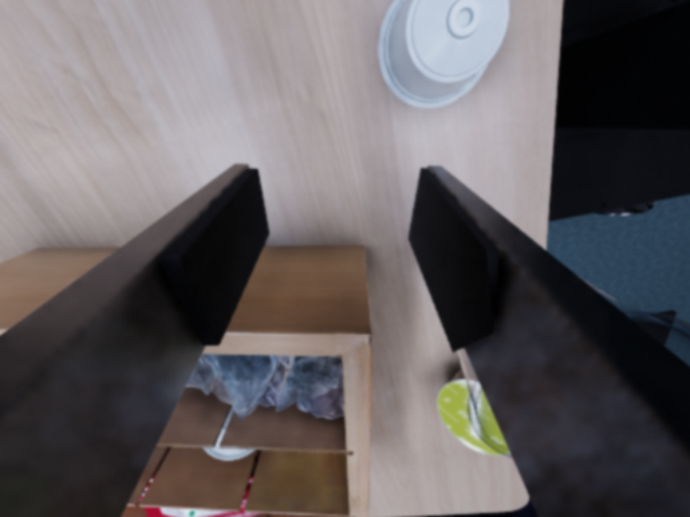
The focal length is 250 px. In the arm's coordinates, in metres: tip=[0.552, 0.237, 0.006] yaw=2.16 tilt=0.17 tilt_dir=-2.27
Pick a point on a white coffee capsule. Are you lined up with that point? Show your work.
White coffee capsule: pixel (468, 10)
Going straight down, the gripper lands at: (345, 166)
Error right in the picture ~ 0.044 m
Error up in the picture ~ 0.060 m
Picture right, in the arm's axes = (cos(yaw), sin(yaw)) = (cos(2.16), sin(2.16)) = (-0.556, 0.831)
Picture up, in the arm's axes = (-sin(yaw), cos(yaw)) = (-0.831, -0.556)
Move = error right * picture right + error up * picture up = 0.044 * (-0.556, 0.831) + 0.060 * (-0.831, -0.556) = (-0.074, 0.003) m
New position = tip + move = (0.552, 0.237) + (-0.074, 0.003) = (0.478, 0.240) m
Length of the move = sqrt((-0.074)**2 + 0.003**2) = 0.074 m
Lined up (within 0.02 m)? 0.074 >= 0.02, so no
